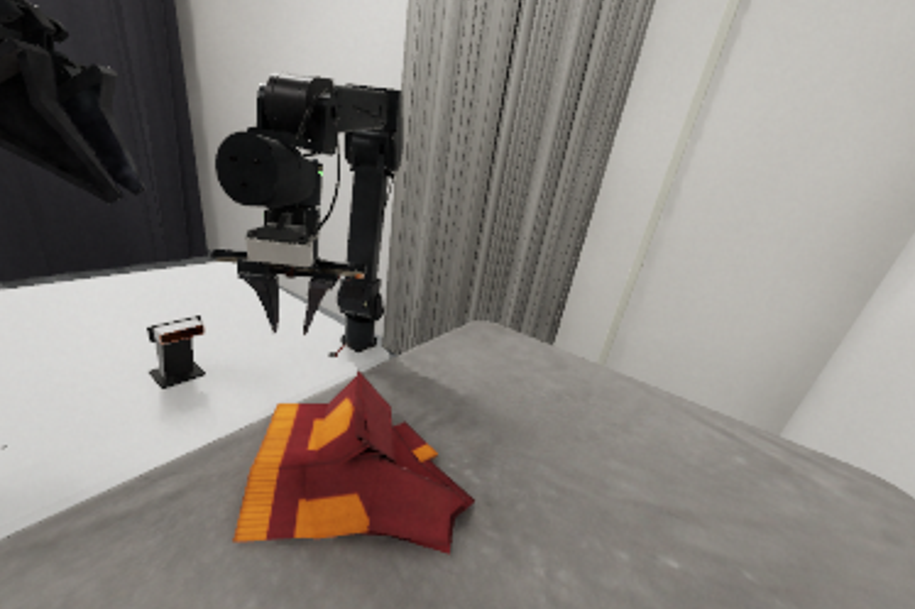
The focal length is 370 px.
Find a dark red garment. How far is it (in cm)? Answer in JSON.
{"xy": [316, 446], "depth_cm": 48.8}
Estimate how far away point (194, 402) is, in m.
0.56
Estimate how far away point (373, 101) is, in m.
0.51
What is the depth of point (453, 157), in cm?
163.7
